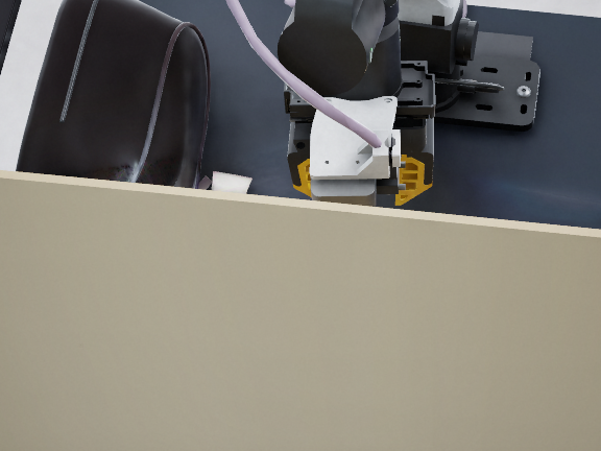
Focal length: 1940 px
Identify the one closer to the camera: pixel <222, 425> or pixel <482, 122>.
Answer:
pixel <222, 425>
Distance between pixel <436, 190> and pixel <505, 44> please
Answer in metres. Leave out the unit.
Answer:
0.17
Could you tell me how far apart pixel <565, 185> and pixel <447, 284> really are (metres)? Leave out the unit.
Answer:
0.56
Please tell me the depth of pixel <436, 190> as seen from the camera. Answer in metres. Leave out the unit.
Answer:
1.69
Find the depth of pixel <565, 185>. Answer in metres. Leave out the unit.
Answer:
1.68
